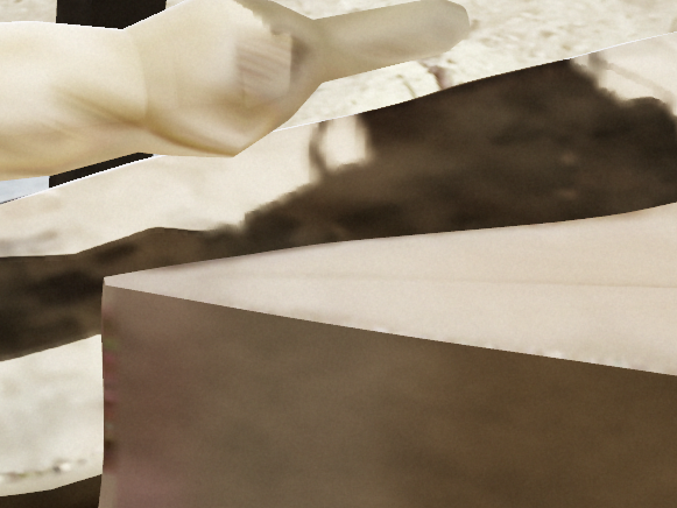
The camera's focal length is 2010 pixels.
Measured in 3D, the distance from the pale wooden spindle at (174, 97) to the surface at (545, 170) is 13.4 centimeters.
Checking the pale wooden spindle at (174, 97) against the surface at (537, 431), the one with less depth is the surface at (537, 431).
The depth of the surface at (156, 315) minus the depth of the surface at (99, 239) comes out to -14.1 centimeters.
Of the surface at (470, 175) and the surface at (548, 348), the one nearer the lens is the surface at (548, 348).
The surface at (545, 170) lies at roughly 55.6 centimeters from the camera.
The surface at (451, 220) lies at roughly 53.4 centimeters from the camera.
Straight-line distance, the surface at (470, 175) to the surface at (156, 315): 19.6 centimeters.
